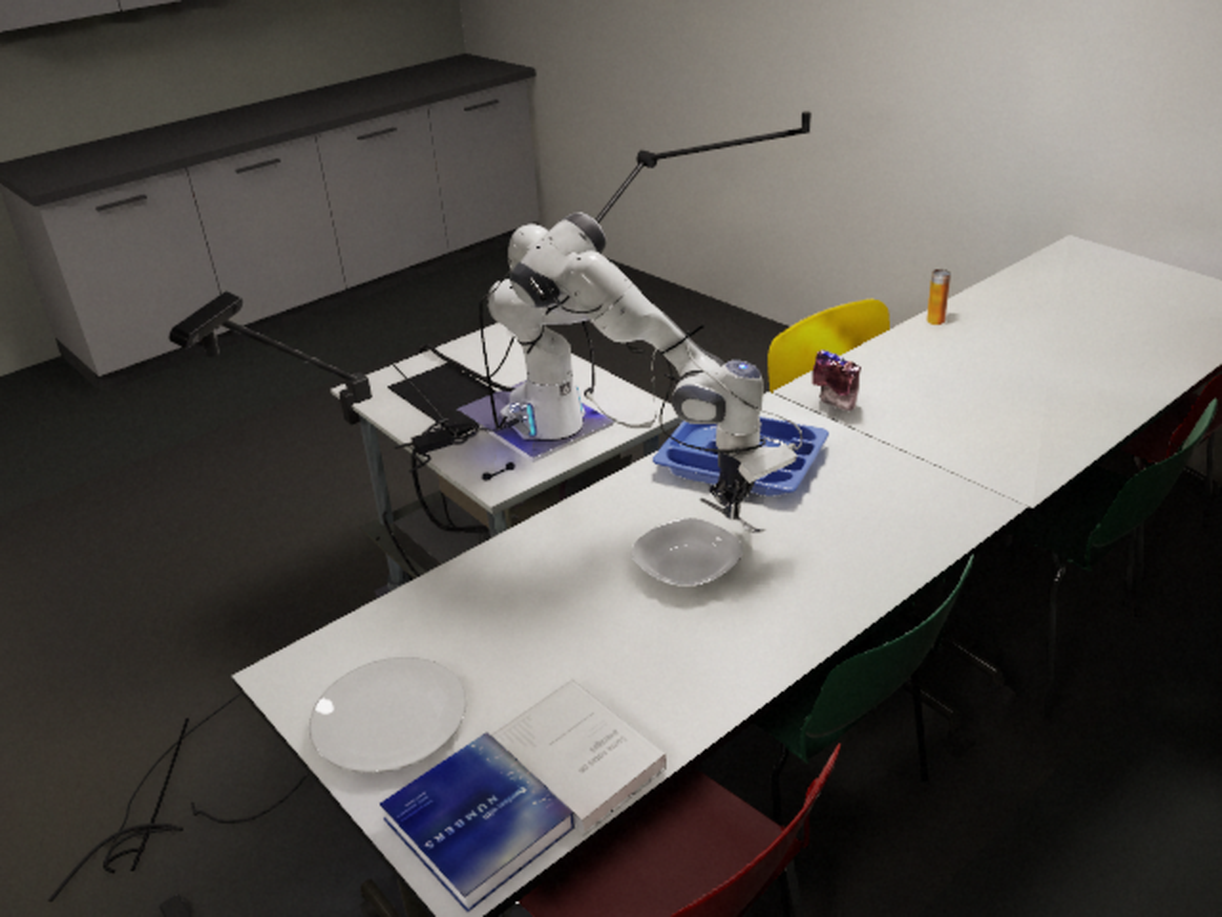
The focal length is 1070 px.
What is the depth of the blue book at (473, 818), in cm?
162.4
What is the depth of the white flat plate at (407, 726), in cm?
182.1
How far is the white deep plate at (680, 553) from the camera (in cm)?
219.8
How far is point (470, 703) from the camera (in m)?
1.93
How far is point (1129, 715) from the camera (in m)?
2.78
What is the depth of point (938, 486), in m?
2.42
